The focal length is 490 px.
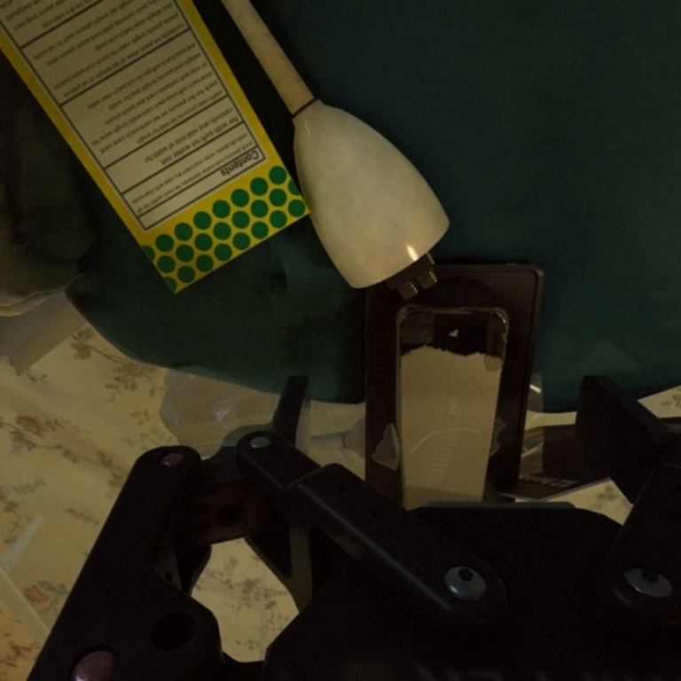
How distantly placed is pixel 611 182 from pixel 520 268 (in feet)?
0.119

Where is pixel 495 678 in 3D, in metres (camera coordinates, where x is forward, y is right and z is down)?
(0.064, 0.020, 0.044)

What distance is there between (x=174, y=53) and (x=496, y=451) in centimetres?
16.7

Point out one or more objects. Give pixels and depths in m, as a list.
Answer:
- yellow box [229,191]: 0.133 m

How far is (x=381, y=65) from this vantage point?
134 millimetres

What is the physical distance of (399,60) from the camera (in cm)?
13.3

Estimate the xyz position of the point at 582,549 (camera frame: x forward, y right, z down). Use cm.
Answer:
(8.4, 4.1, 3.6)

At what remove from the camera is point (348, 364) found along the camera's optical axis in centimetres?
19.5

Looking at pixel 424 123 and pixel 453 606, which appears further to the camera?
pixel 424 123

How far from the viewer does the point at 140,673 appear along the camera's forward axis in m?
0.062

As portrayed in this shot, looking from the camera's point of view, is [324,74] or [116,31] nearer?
[116,31]

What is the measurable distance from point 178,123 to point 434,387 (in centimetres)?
11.4

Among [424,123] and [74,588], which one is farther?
[424,123]

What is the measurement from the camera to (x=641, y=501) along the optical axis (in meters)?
0.086

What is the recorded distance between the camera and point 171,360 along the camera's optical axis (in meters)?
0.201

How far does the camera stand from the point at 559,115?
5.44 inches

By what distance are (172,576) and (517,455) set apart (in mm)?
140

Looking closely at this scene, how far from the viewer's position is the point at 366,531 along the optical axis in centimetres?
8.0
